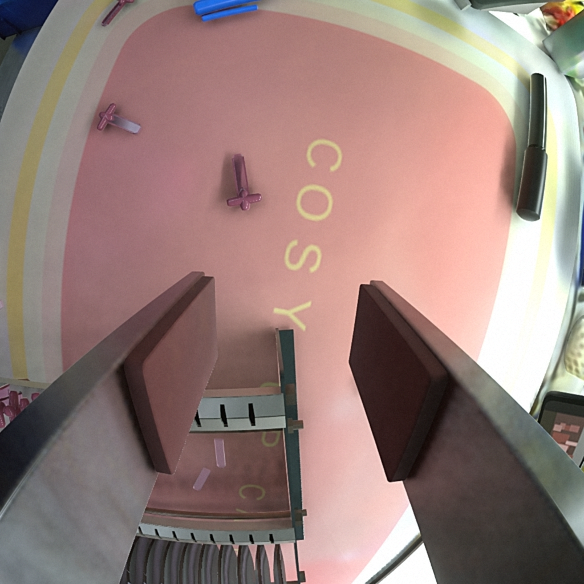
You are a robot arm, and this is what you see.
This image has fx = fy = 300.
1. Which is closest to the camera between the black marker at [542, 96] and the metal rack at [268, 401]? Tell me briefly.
That's the metal rack.
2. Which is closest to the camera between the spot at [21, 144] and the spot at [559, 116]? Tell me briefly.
That's the spot at [21, 144].
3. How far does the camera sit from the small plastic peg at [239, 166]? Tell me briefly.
About 141 millimetres.
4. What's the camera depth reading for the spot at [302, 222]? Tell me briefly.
Roughly 153 millimetres from the viewpoint.
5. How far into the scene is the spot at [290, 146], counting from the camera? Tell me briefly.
About 145 millimetres.
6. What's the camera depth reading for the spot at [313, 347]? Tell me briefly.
Its depth is about 165 millimetres.
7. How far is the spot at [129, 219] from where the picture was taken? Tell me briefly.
About 143 millimetres from the camera.
